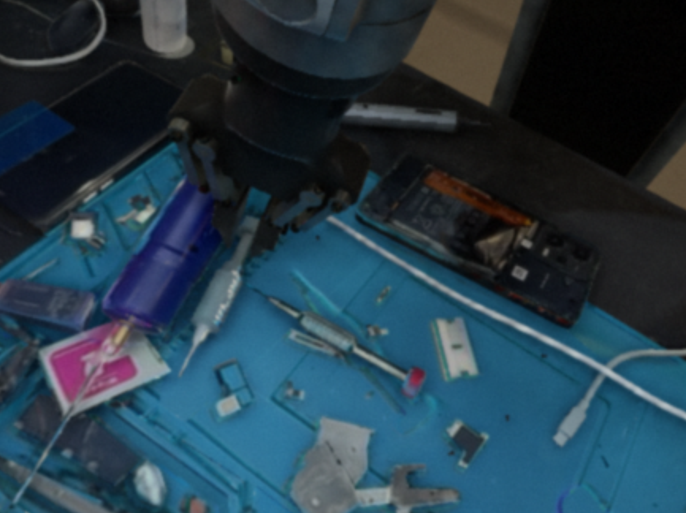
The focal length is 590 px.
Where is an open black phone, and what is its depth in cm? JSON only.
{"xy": [460, 219], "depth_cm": 42.2}
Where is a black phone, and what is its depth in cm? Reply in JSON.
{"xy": [62, 173], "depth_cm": 38.6}
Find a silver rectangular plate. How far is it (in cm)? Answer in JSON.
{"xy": [463, 342], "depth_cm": 37.0}
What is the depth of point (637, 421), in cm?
36.1
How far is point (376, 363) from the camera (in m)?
0.343
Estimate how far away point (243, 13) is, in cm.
17.9
